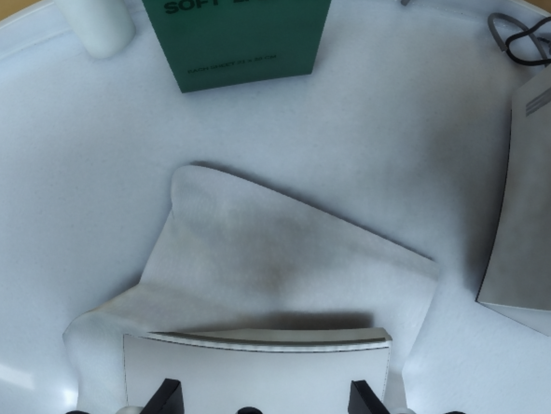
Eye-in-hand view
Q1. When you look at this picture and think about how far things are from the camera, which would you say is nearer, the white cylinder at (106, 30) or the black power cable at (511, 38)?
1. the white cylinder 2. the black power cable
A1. 1. the white cylinder

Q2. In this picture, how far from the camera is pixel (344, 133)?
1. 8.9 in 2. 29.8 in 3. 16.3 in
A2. 1. 8.9 in

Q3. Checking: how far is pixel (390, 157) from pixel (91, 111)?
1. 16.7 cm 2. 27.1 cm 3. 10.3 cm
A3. 2. 27.1 cm

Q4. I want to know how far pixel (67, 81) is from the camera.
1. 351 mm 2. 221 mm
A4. 2. 221 mm

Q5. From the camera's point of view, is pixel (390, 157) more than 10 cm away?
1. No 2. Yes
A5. 2. Yes

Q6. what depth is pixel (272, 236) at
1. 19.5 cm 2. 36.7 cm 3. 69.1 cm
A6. 1. 19.5 cm

